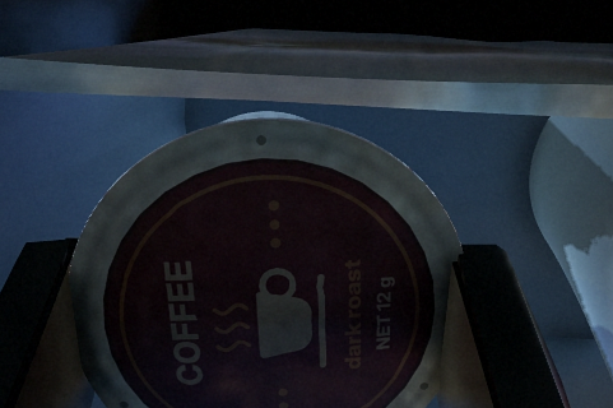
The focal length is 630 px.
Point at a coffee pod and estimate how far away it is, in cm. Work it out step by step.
Location: (199, 298)
Opposite edges: (71, 260), (444, 327)
Size in pixels = √((444 - 71)² + (327 - 260)²) = 379 px
Physical size ≈ 4.7 cm
Depth = focal length · physical size / size in pixels = 630 · 4.7 / 379 = 7.8 cm
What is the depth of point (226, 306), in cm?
7.7
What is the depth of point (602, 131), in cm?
14.2
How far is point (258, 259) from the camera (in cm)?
7.5
